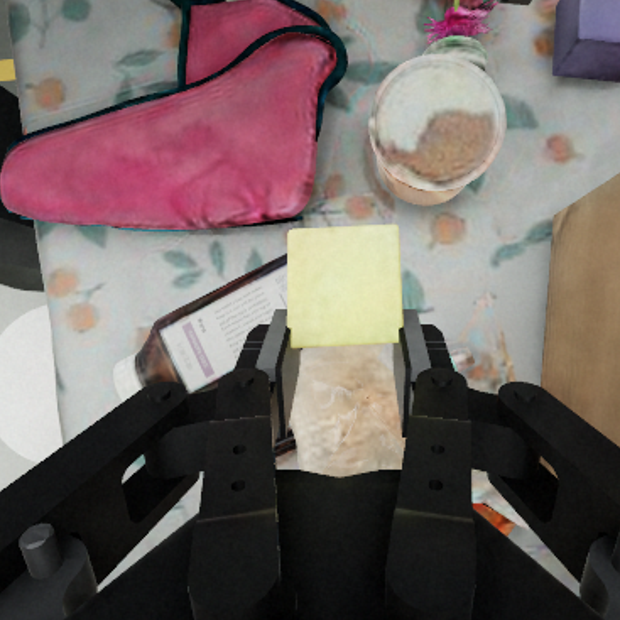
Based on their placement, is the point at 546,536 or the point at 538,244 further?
the point at 538,244

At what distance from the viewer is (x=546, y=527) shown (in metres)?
0.107

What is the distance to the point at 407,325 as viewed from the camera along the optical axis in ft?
0.495

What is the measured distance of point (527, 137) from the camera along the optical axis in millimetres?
351

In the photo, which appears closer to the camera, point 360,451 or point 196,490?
point 360,451

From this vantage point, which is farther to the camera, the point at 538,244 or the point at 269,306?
the point at 538,244

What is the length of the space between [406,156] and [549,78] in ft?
0.479

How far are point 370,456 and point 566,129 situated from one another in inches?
10.23

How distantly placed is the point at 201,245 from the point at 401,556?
32.2cm

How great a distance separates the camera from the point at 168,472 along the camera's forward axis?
0.126 metres

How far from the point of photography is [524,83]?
35.2 cm

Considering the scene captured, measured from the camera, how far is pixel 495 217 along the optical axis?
1.150ft

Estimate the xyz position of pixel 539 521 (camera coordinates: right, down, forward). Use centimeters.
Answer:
(4.9, 4.5, 10.9)

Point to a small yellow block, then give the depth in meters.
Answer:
(365, 261), 0.151 meters

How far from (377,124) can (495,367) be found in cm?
17.6

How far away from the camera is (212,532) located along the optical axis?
7.9cm

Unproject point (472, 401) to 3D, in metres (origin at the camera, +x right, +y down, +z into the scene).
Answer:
(0.039, 0.022, 0.124)

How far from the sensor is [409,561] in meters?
0.072
